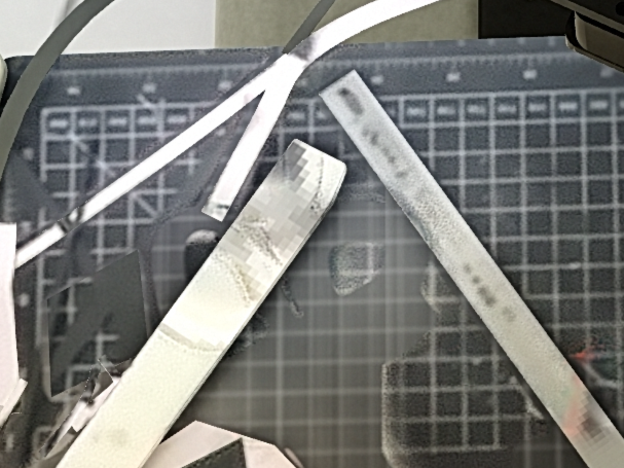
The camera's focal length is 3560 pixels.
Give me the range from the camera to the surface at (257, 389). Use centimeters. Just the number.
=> 113.6
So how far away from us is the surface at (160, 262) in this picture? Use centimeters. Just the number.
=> 115.2
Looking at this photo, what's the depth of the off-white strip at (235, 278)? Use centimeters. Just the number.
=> 114.2
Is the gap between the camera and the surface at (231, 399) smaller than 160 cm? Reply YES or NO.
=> YES
